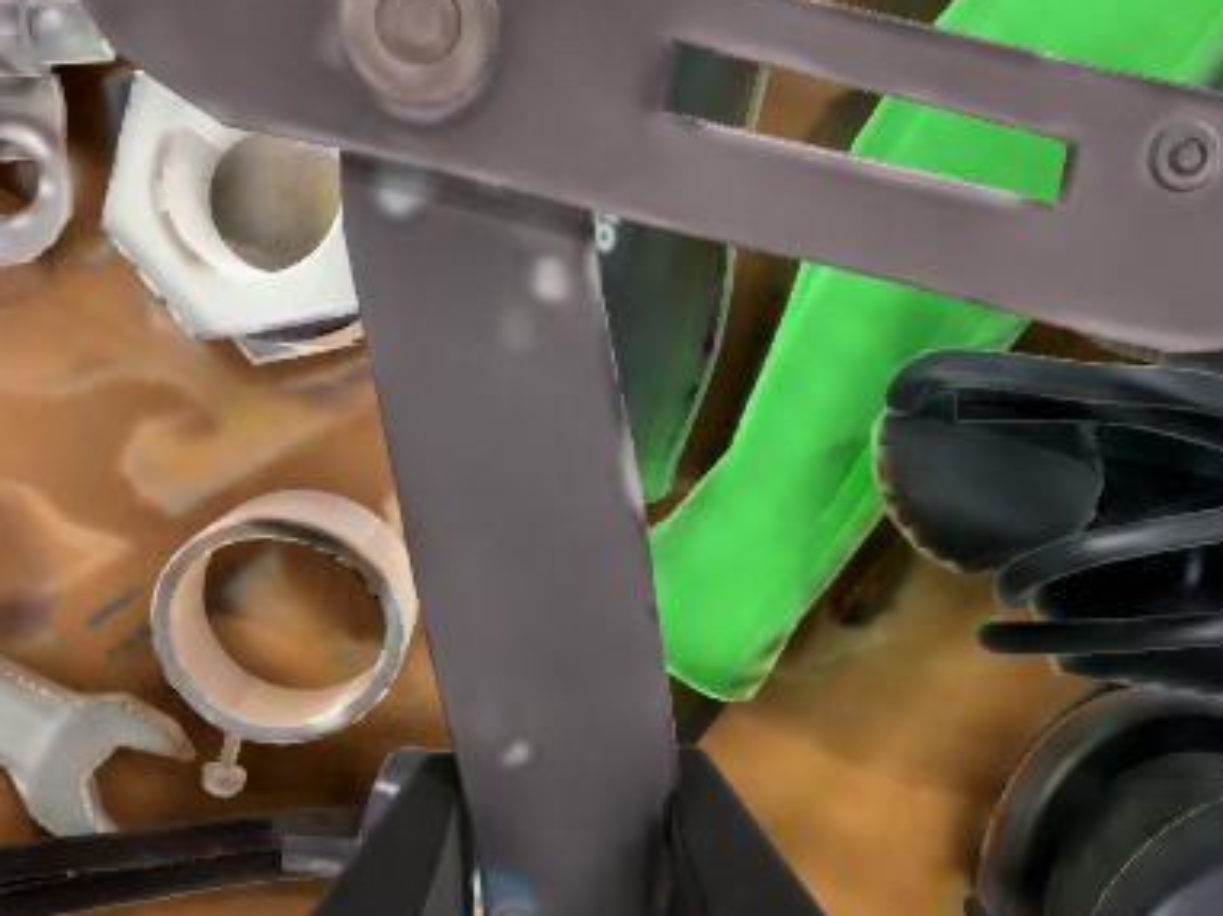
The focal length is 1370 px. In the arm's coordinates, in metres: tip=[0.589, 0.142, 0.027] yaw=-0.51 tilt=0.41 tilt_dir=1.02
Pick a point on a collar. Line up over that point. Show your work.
Collar: at (315, 520)
Going straight down, the gripper lands at: (556, 604)
Error right in the picture ≈ -0.029 m
Error up in the picture ≈ 0.015 m
Picture right, in the arm's axes = (cos(yaw), sin(yaw)) = (cos(-0.51), sin(-0.51)) = (0.873, -0.488)
Picture up, in the arm's axes = (-sin(yaw), cos(yaw)) = (0.488, 0.873)
Move = error right × picture right + error up × picture up = -0.029 × (0.873, -0.488) + 0.015 × (0.488, 0.873) = (-0.018, 0.027) m
Goal = tip + move = (0.589, 0.142) + (-0.018, 0.027) = (0.571, 0.169) m
Distance to move = √((-0.018)² + 0.027²) = 0.032 m
Lined up before the move (within 0.02 m)? 0.032 ≥ 0.02, so no
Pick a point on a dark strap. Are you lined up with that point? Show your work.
Dark strap: at (267, 847)
Going straight down, the gripper lands at: (556, 604)
Error right in the picture ≈ -0.038 m
Error up in the picture ≈ -0.028 m
Picture right, in the arm's axes = (cos(yaw), sin(yaw)) = (cos(-0.51), sin(-0.51)) = (0.873, -0.488)
Picture up, in the arm's axes = (-sin(yaw), cos(yaw)) = (0.488, 0.873)
Move = error right × picture right + error up × picture up = -0.038 × (0.873, -0.488) + (-0.028) × (0.488, 0.873) = (-0.047, -0.006) m
Goal = tip + move = (0.589, 0.142) + (-0.047, -0.006) = (0.542, 0.136) m
Distance to move = √((-0.047)² + (-0.006)²) = 0.047 m
Lined up (within 0.02 m)? 0.047 ≥ 0.02, so no
